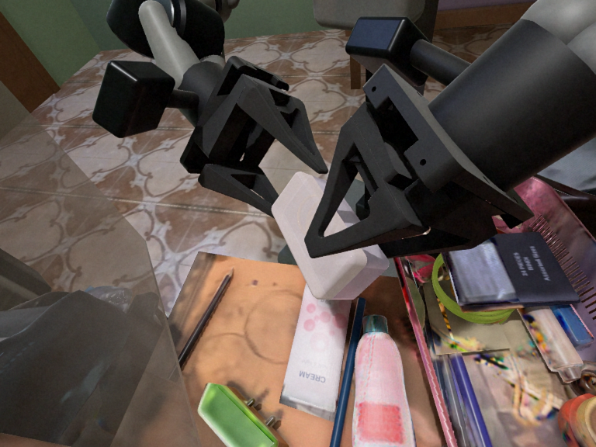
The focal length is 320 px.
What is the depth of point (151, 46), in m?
0.269
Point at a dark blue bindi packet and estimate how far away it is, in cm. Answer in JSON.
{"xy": [493, 278], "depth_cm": 25.9}
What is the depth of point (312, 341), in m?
0.276
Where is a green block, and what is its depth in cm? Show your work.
Pixel: (228, 419)
Endpoints: (223, 442), (253, 408)
Size in the image = √((253 - 223)² + (442 - 408)²) = 45 px
Physical size ≈ 3.3 cm
Distance = focal length · physical size / size in the image = 320 · 3.3 / 45 = 23.5 cm
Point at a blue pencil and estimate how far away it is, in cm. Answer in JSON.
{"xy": [360, 309], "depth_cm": 29.1}
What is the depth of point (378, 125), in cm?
14.8
